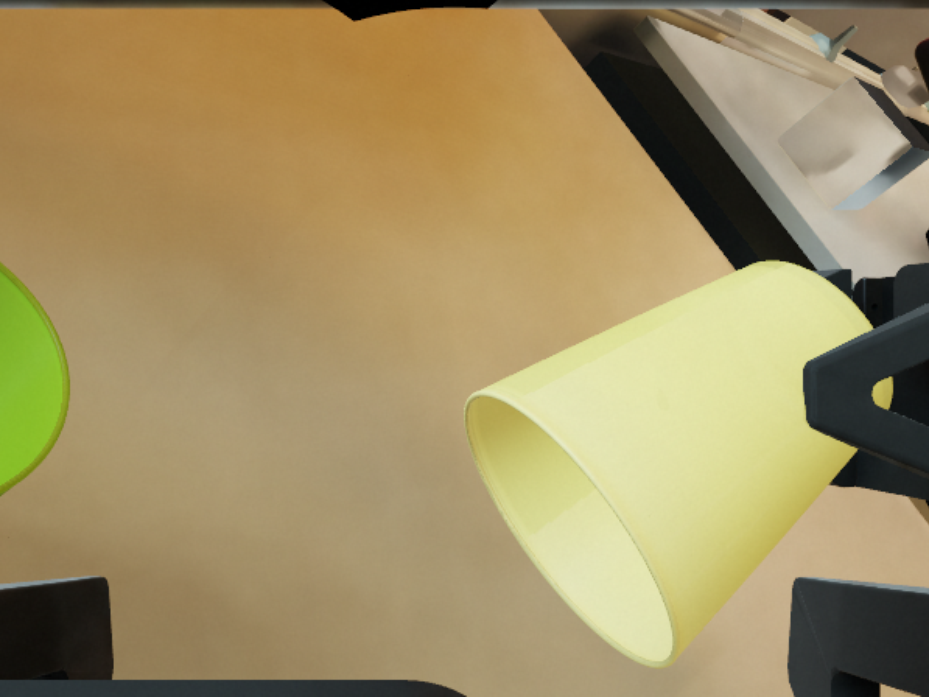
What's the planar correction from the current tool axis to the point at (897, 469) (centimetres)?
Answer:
right: 13.2, then down: 3.2
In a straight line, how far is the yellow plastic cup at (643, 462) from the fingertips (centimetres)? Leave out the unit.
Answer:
8.7
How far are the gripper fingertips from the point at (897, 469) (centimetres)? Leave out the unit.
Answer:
21.2
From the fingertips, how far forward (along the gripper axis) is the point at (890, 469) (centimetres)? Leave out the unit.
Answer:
16.6
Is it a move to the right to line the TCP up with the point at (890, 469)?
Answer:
yes
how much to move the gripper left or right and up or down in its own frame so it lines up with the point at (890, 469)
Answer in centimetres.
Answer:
right: 13.1, then down: 3.3
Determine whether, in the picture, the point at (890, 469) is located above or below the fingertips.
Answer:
above
